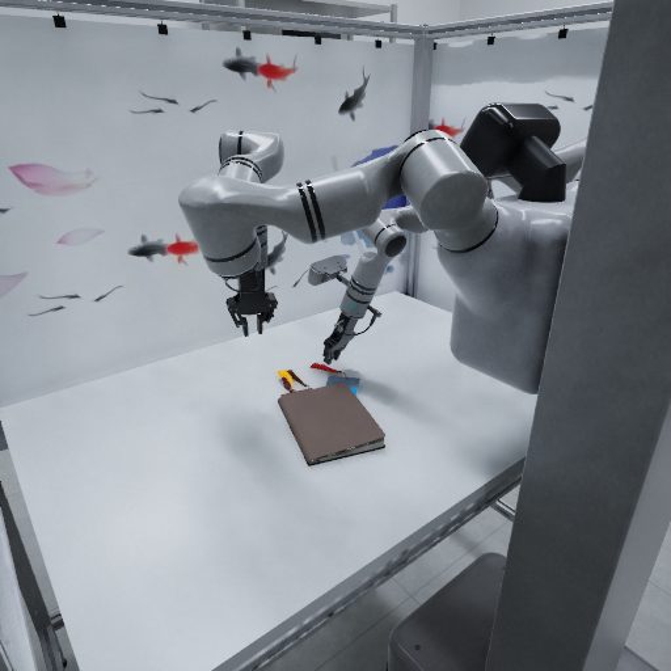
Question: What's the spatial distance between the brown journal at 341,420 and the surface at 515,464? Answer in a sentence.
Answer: As the crow flies, the brown journal at 341,420 to the surface at 515,464 is 31.8 centimetres.

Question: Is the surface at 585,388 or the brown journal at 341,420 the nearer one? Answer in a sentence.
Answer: Depth-wise, of the surface at 585,388 and the brown journal at 341,420, the nearer is the surface at 585,388.

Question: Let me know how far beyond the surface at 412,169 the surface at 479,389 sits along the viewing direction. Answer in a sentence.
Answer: The depth of the surface at 479,389 minus the depth of the surface at 412,169 comes out to 52.5 centimetres.

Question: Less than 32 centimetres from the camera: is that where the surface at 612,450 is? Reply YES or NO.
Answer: NO

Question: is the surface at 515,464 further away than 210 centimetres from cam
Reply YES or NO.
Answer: NO

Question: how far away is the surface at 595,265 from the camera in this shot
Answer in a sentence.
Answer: The surface at 595,265 lies at roughly 59.3 centimetres from the camera.

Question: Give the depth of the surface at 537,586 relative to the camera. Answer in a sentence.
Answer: From the viewpoint of this photo, the surface at 537,586 is 80.2 centimetres away.

